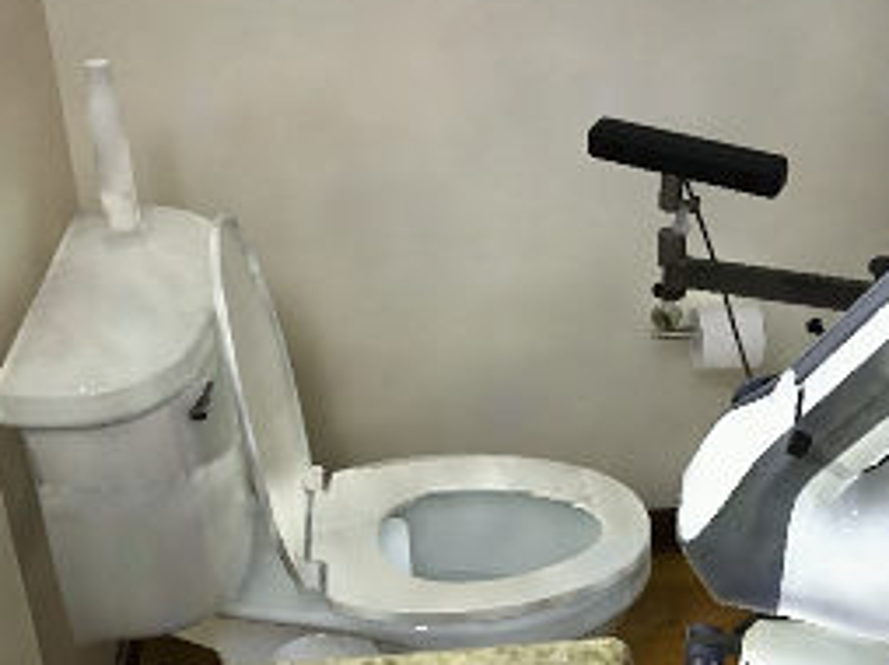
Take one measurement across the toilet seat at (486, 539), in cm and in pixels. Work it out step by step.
Actual size ≈ 43.7 cm
Edges: (311, 539), (651, 539)
Apparent size = 651 - 311 = 340 px
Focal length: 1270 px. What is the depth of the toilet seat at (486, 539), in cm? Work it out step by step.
Distance = focal length × actual size / apparent size = 1270 × 43.7 / 340 = 163.2 cm
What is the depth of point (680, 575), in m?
2.251
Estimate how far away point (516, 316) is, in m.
2.016
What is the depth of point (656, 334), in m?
1.987
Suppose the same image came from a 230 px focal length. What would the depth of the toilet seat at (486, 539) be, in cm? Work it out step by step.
Distance = focal length × actual size / apparent size = 230 × 43.7 / 340 = 29.6 cm
